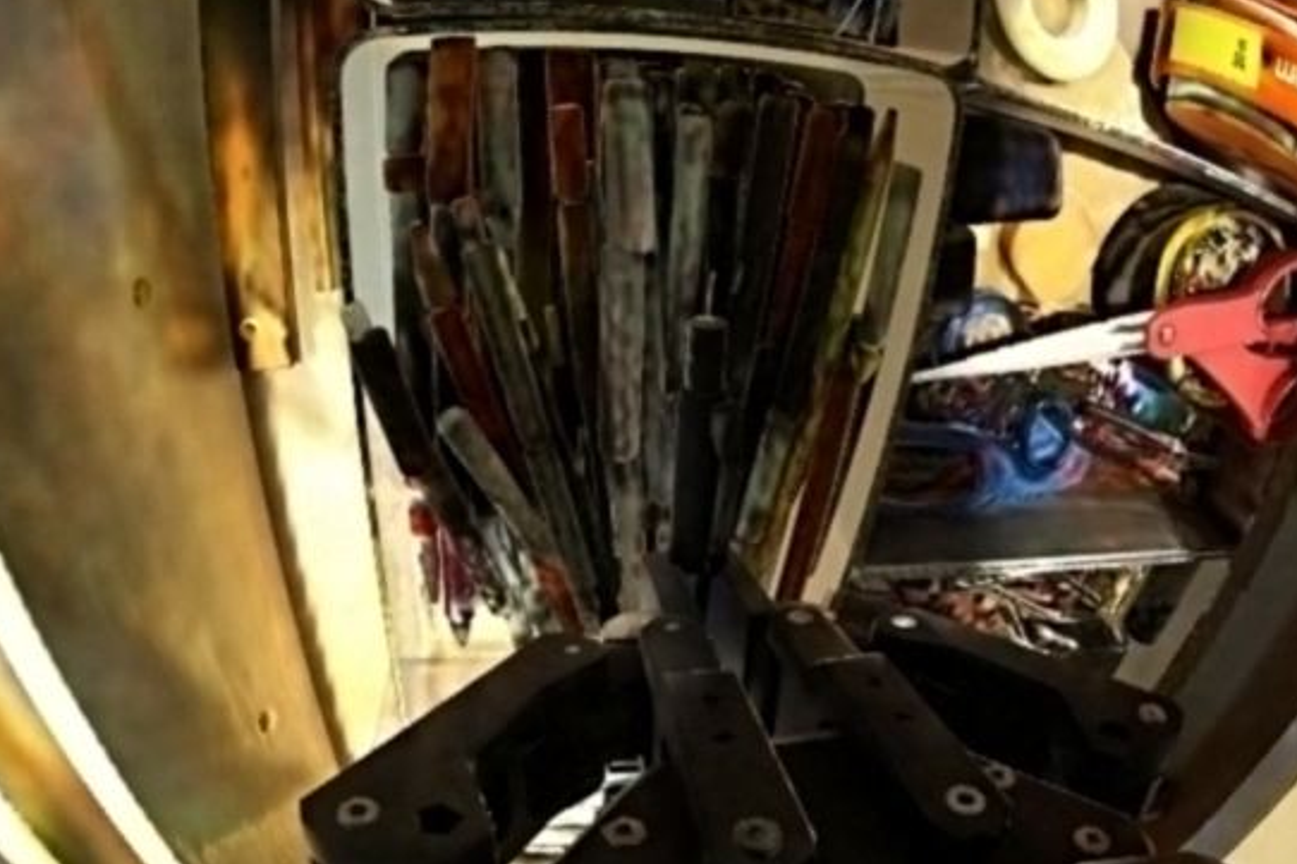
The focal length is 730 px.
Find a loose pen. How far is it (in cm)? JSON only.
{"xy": [616, 376], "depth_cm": 18.8}
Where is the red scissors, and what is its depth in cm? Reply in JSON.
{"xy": [1226, 317], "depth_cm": 16.7}
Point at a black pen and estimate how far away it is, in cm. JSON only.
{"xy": [707, 463], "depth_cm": 13.9}
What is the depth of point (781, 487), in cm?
21.5
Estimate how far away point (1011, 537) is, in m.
0.239
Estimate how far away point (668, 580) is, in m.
0.149
